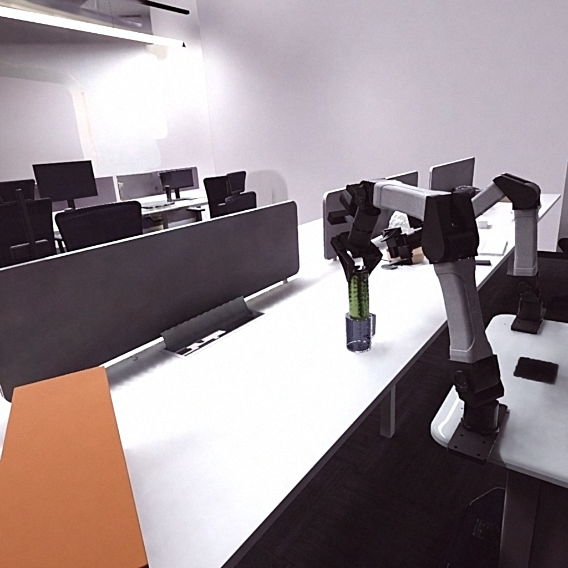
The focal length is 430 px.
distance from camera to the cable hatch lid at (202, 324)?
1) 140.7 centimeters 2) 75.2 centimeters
1
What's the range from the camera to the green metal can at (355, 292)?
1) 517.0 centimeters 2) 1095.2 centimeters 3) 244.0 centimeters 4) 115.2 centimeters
4
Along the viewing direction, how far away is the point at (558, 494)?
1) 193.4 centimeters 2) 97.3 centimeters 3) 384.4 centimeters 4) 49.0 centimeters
2
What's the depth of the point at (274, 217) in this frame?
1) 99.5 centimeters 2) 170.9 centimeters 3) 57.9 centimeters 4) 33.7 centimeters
2
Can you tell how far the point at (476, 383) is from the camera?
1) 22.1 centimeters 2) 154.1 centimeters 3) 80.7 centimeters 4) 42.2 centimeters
3
